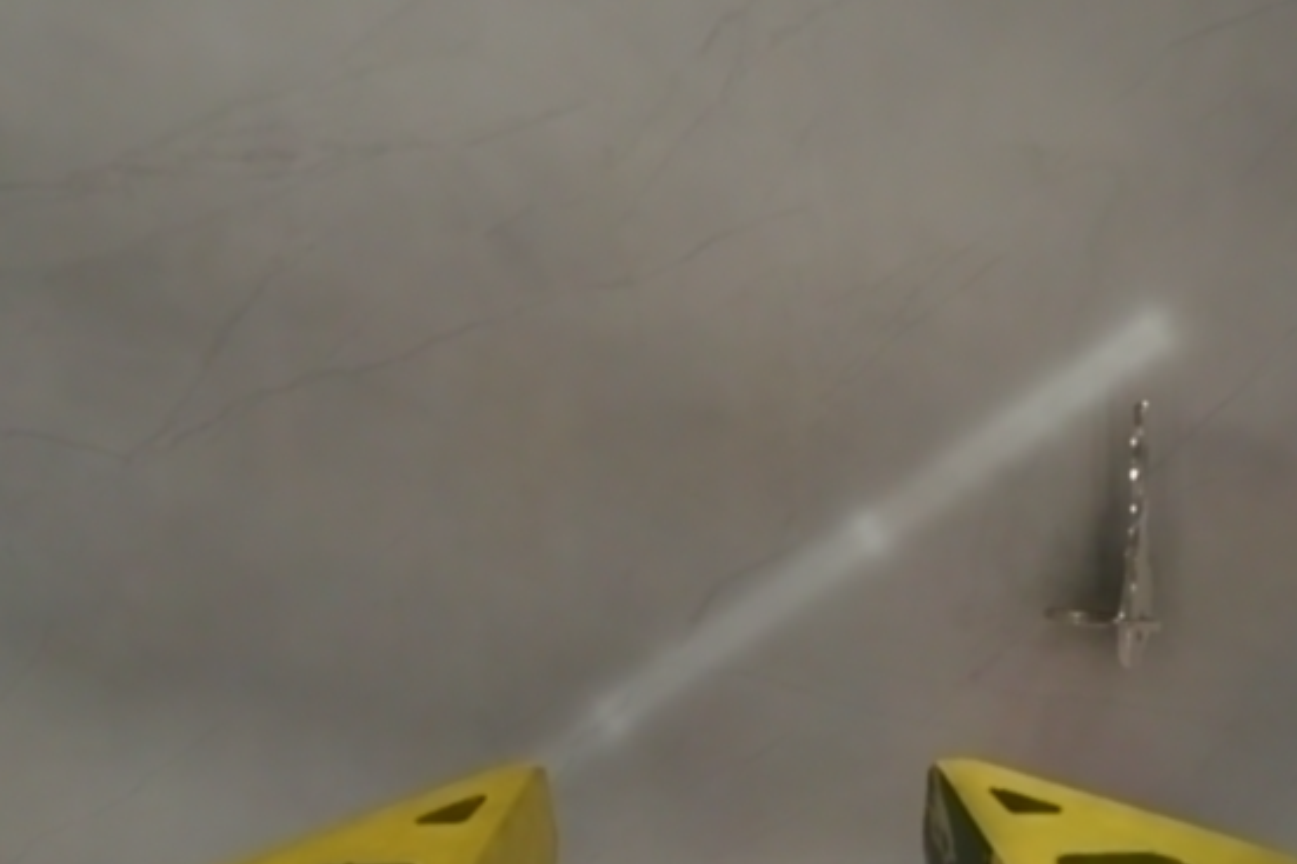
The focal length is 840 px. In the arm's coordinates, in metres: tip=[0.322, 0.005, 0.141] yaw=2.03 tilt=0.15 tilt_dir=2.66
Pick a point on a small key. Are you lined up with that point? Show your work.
Small key: pixel (1140, 582)
Going straight down, the gripper lands at: (697, 590)
Offset right in the picture ~ 0.074 m
Offset up in the picture ~ -0.001 m
Picture right, in the arm's axes = (cos(yaw), sin(yaw)) = (cos(2.03), sin(2.03)) = (-0.443, 0.896)
Picture up, in the arm's axes = (-sin(yaw), cos(yaw)) = (-0.896, -0.443)
Move = offset right * picture right + offset up * picture up = 0.074 * (-0.443, 0.896) + (-0.001) * (-0.896, -0.443) = (-0.032, 0.067) m
Goal = tip + move = (0.322, 0.005) + (-0.032, 0.067) = (0.290, 0.072) m
Distance to move = sqrt((-0.032)**2 + 0.067**2) = 0.074 m
Lined up (within 0.02 m)? 0.074 >= 0.02, so no
